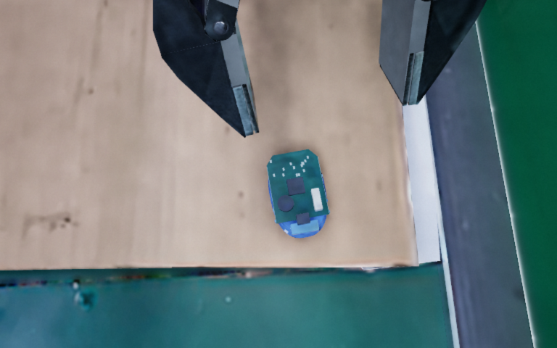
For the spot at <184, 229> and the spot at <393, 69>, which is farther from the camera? That would be the spot at <184, 229>.
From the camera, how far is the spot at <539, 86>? It's roughly 9.7 inches from the lens.
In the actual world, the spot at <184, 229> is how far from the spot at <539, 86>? Close to 9.3 inches.
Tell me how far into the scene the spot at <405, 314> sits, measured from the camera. Around 8.1 inches.
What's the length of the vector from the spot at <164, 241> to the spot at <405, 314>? 5.4 inches or so.
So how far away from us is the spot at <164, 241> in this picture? Roughly 8.5 inches from the viewpoint.
